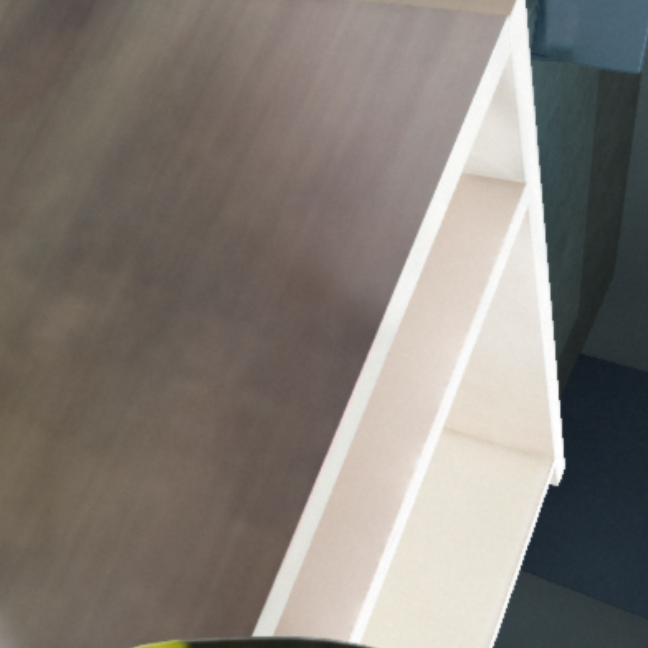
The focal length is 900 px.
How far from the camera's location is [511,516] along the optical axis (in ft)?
2.565

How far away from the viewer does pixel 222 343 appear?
314 mm

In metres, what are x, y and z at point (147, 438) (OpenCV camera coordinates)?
(-0.061, 0.040, 0.305)

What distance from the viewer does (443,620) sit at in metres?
0.757

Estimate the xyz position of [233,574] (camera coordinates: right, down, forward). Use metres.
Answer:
(-0.028, 0.079, 0.276)

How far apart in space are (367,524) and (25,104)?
0.234m

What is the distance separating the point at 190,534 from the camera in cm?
28.5

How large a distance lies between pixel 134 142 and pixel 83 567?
172 mm

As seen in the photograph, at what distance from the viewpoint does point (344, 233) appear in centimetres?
32.1

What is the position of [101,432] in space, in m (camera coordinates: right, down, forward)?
(-0.078, 0.038, 0.311)

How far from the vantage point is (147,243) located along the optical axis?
0.342m

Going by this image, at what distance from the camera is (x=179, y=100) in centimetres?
37.0

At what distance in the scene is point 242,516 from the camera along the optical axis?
0.284 meters

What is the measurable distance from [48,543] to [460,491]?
0.555m

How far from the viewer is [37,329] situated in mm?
338

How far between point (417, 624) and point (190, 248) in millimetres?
529
